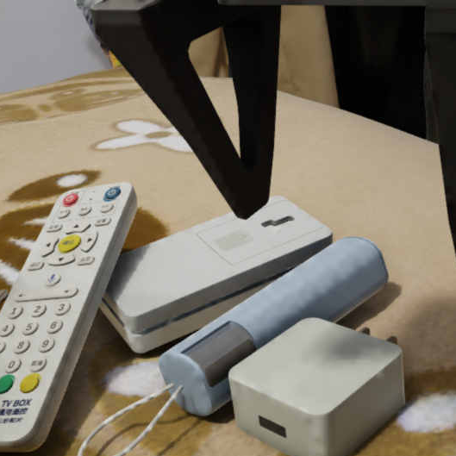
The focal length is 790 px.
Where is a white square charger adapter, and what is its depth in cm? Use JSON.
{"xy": [302, 390], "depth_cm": 27.1}
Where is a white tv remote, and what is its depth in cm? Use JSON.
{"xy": [34, 382], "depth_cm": 29.9}
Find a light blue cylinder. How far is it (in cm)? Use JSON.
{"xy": [205, 392], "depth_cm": 29.1}
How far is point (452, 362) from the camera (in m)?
0.310
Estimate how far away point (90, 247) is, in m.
0.352
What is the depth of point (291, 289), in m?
0.323
